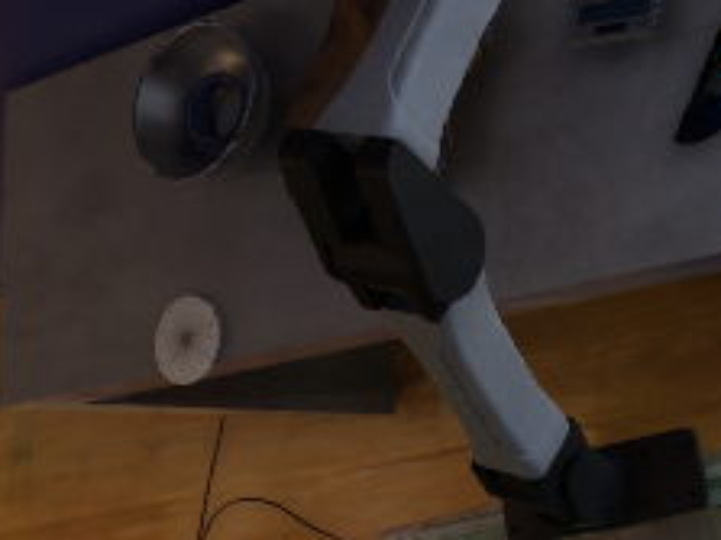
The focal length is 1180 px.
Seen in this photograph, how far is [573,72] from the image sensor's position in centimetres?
118.6

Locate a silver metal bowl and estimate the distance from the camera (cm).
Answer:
(176, 59), 150.3 cm

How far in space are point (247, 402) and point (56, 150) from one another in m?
0.503

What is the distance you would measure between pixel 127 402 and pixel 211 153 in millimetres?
460

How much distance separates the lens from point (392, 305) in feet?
2.629

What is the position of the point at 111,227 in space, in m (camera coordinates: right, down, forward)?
(-0.309, -0.057, 1.618)

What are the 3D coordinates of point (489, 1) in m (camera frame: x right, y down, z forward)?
(0.085, -0.178, 0.773)

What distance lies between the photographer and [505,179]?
122.4 cm

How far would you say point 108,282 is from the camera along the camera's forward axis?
1.605 m

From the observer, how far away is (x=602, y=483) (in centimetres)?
94.6

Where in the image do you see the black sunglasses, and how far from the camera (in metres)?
[706, 108], 1.045 metres

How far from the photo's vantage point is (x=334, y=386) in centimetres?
212.3

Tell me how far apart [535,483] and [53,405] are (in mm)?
994

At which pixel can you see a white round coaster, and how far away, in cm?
[189, 321], 148.8 cm

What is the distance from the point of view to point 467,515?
1.175 meters

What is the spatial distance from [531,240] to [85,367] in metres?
0.674

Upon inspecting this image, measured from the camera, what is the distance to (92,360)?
5.257 feet
